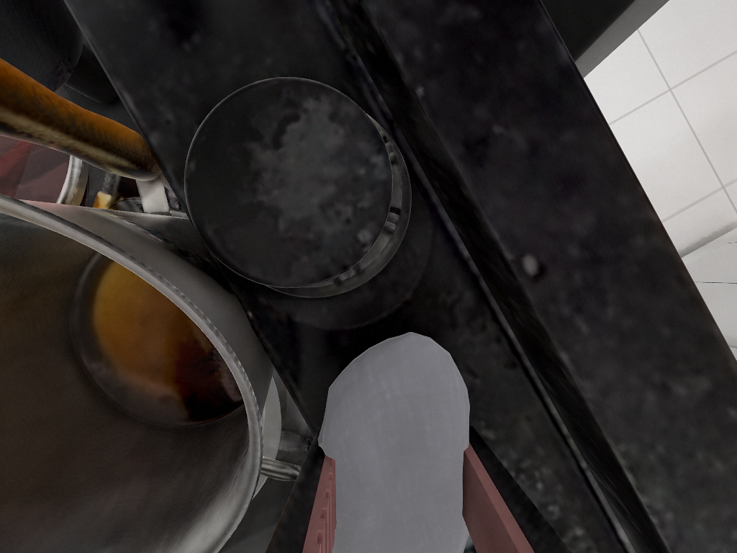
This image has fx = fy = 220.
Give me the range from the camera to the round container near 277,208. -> 7.1 cm
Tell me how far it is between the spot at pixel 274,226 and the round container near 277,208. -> 0.6 cm
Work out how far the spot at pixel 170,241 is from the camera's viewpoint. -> 8.3 cm
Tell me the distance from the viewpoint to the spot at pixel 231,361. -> 6.4 cm
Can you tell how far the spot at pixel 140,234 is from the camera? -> 7.4 cm
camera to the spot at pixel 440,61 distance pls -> 6.8 cm
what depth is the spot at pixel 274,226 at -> 7.1 cm
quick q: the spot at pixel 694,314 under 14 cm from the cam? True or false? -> True
